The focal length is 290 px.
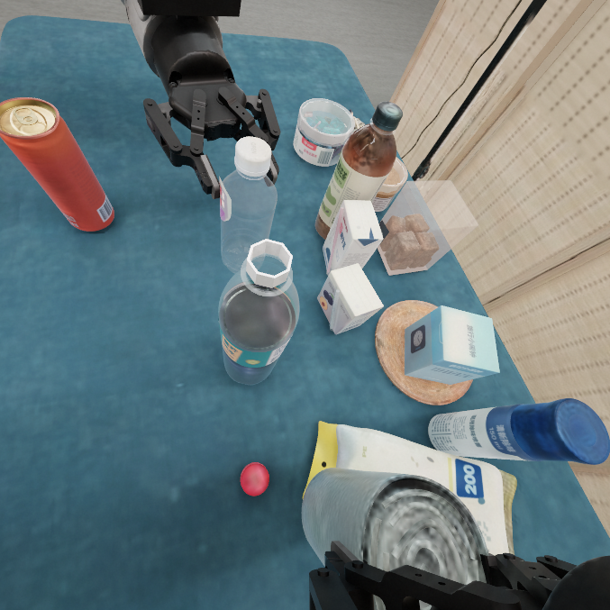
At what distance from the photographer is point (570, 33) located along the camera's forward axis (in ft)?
2.399

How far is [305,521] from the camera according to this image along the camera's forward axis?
0.236m

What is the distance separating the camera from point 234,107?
0.305m

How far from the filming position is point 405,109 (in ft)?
4.063

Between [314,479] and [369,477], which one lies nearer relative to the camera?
[369,477]

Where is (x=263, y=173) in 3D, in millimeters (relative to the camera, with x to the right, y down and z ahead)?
(-39, -123, 271)

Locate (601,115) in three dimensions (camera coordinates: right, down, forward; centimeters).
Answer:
(67.6, -43.1, 69.8)

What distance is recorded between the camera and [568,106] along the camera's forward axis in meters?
0.754

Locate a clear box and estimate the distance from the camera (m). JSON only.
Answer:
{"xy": [400, 232], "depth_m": 0.429}

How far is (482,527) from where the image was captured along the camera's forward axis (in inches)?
11.99

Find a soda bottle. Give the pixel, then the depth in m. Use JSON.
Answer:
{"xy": [261, 327], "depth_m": 0.185}

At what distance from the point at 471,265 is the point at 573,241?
1.007 feet

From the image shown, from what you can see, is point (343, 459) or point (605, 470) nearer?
point (343, 459)

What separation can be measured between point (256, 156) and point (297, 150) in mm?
323

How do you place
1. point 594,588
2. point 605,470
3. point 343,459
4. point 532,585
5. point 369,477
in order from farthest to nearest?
point 605,470 → point 343,459 → point 369,477 → point 532,585 → point 594,588

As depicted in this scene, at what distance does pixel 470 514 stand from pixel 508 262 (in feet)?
3.237

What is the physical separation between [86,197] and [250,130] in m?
0.215

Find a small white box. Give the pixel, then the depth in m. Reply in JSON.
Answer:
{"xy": [351, 305], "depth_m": 0.336}

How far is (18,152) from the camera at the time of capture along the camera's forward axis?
0.271 metres

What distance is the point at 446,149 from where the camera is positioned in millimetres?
1101
